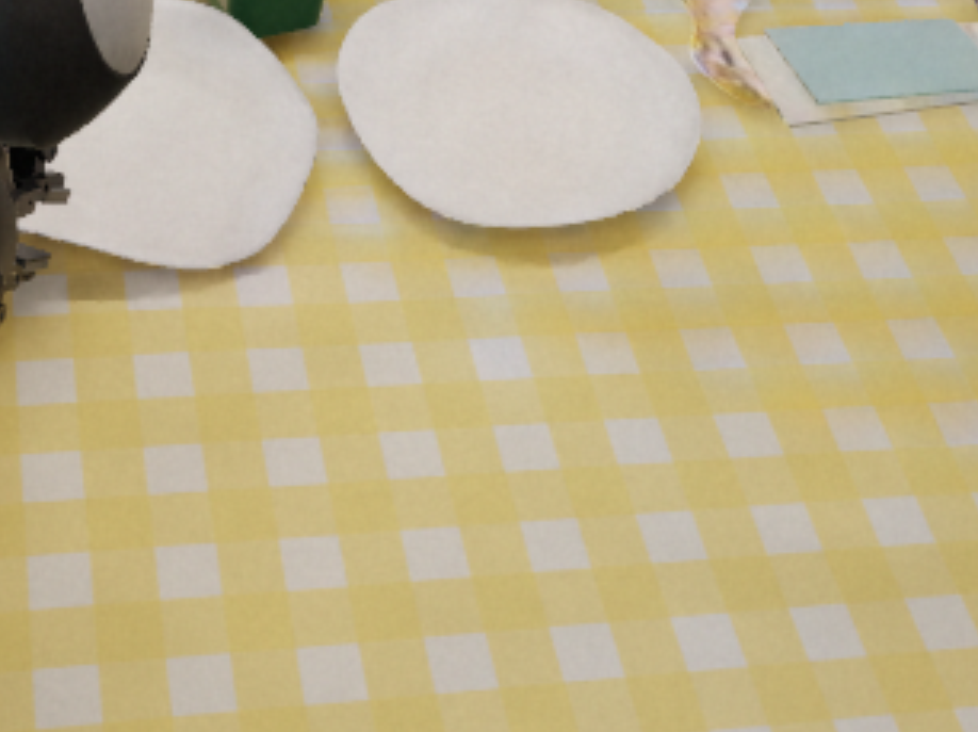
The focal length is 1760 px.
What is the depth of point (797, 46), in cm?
105.7
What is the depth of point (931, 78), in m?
1.049
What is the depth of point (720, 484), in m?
0.832
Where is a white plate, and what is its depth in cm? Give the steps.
Position in the image: (544, 110)
Opposite edges: (345, 107), (699, 107)
Apparent size = 699 - 345 = 354 px
True size ~ 20.0 cm
Depth = focal length * true size / apparent size = 1760 * 20.0 / 354 = 99.4 cm
